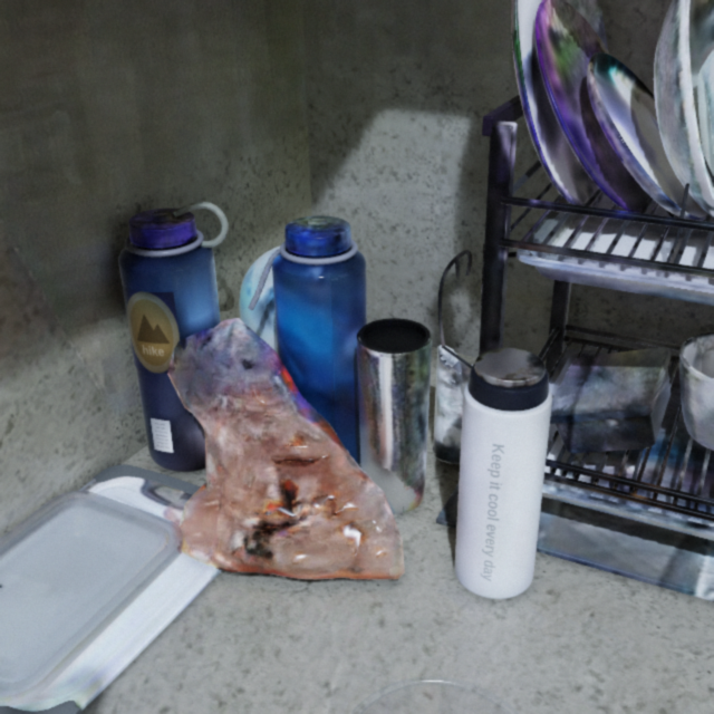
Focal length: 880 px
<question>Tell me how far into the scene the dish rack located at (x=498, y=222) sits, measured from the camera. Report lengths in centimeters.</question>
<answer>72.2</answer>
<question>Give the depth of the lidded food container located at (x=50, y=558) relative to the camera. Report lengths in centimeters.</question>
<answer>82.5</answer>
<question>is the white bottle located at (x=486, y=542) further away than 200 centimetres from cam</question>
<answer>no</answer>
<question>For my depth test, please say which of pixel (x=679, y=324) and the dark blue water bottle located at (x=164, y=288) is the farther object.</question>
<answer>pixel (x=679, y=324)</answer>
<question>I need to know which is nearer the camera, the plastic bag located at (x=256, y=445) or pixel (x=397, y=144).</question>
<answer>plastic bag located at (x=256, y=445)</answer>
